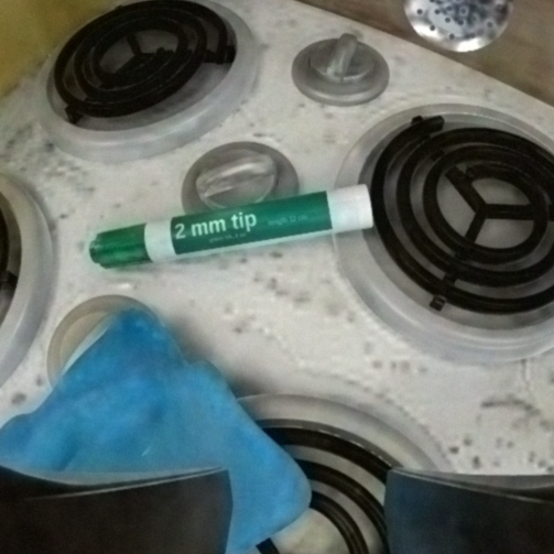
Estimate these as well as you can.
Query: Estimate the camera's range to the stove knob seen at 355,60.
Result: Depth: 245mm.
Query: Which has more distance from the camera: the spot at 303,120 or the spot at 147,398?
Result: The spot at 303,120.
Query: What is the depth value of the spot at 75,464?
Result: Its depth is about 171mm.
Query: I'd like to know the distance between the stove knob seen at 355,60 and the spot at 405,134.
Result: I get 64mm.
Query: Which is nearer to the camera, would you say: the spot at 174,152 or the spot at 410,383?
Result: It's the spot at 410,383.
